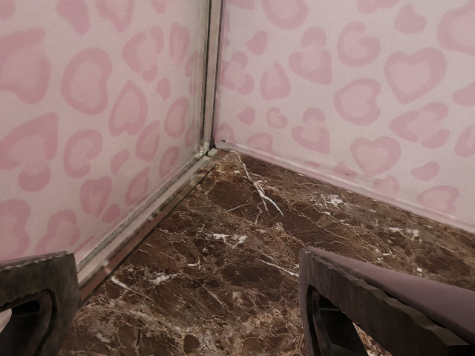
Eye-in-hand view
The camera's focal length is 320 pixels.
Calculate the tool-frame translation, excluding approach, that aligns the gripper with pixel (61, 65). 157 mm left and 72 mm up
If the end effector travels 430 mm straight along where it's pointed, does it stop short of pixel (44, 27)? Nope
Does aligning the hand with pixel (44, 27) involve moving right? Nope
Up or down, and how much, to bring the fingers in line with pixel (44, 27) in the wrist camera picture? 102 mm up
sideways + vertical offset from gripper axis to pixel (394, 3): 208 mm right and 155 mm up
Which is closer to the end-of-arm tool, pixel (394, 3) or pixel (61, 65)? Pixel (61, 65)
